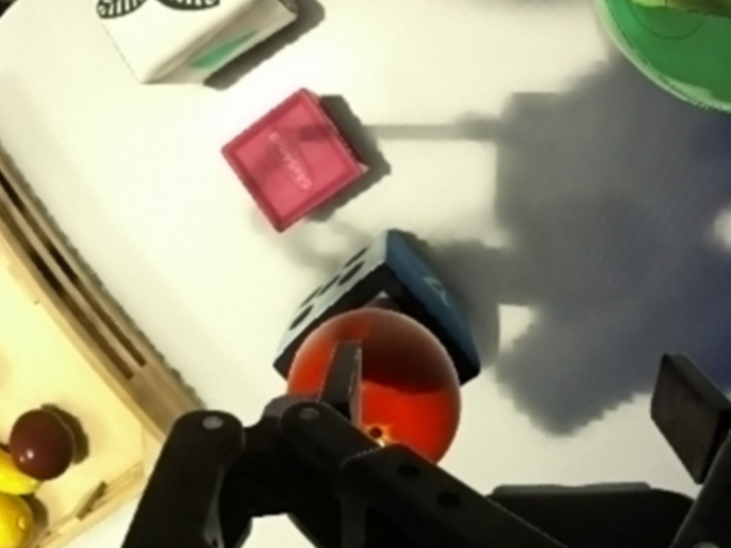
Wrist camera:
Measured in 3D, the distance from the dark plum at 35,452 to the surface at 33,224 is 16 cm.
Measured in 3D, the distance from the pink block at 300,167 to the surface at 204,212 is 10 cm.
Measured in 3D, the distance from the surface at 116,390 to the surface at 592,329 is 30 cm.
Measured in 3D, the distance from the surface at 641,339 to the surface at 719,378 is 8 cm.
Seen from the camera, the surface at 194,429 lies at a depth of 10 cm.
